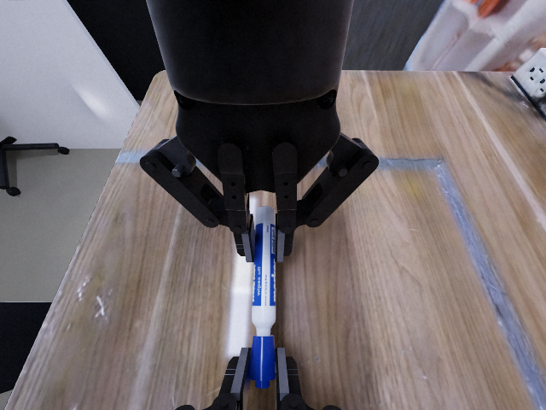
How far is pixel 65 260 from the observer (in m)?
1.081

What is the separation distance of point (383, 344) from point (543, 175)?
327 mm

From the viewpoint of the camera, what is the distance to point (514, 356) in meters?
0.185

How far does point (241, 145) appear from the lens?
98 mm

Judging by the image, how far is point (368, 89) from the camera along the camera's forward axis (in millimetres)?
354

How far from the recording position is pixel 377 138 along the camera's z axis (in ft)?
0.994

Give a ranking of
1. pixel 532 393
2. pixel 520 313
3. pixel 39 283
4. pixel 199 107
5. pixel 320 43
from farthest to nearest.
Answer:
pixel 39 283, pixel 520 313, pixel 532 393, pixel 199 107, pixel 320 43

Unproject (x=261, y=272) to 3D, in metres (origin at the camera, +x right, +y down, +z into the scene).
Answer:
(-0.009, 0.052, 0.155)

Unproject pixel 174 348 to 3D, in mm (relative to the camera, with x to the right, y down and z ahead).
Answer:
(-94, 137, 190)

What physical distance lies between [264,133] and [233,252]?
0.540ft

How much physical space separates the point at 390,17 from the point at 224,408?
1.862m

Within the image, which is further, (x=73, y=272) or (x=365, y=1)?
(x=365, y=1)

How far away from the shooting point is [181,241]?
0.235 m

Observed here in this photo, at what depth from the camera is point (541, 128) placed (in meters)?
0.310

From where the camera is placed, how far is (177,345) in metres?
0.191

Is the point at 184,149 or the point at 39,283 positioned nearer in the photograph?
the point at 184,149

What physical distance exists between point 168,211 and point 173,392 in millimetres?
181
